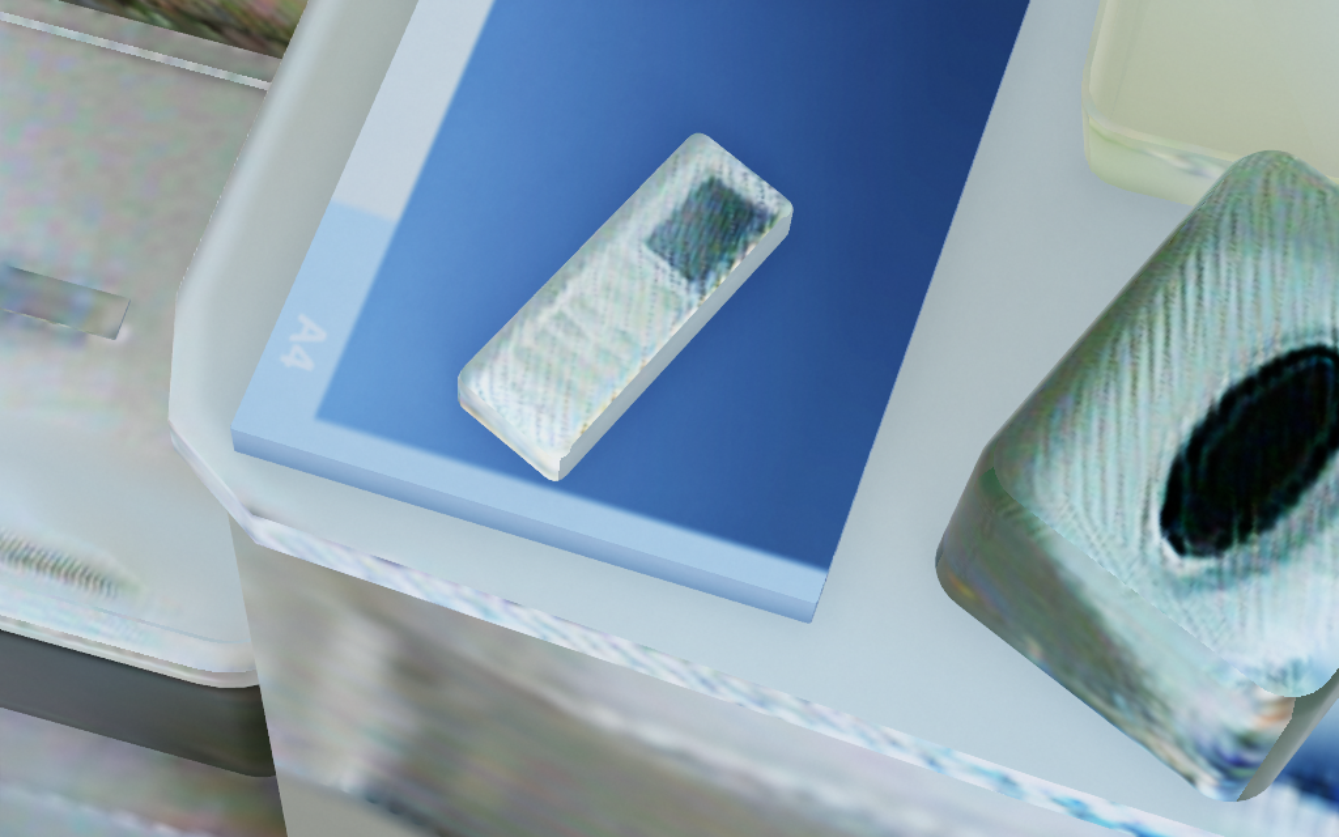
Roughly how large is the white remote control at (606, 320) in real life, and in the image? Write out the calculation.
Actual size ≈ 12.0 cm
Opposite edges: (499, 438), (747, 168)
Size in pixels = √((747 − 499)² + (438 − 168)²) = 367 px
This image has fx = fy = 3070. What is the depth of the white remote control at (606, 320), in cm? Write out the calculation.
Distance = focal length × actual size ÷ size in pixels = 3070 × 12.0 ÷ 367 = 100.4 cm
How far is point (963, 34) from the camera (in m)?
1.026
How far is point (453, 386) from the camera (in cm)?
96.3
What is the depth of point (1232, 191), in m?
0.929
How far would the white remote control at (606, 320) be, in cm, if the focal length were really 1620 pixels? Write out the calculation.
Distance = focal length × actual size ÷ size in pixels = 1620 × 12.0 ÷ 367 = 53.0 cm
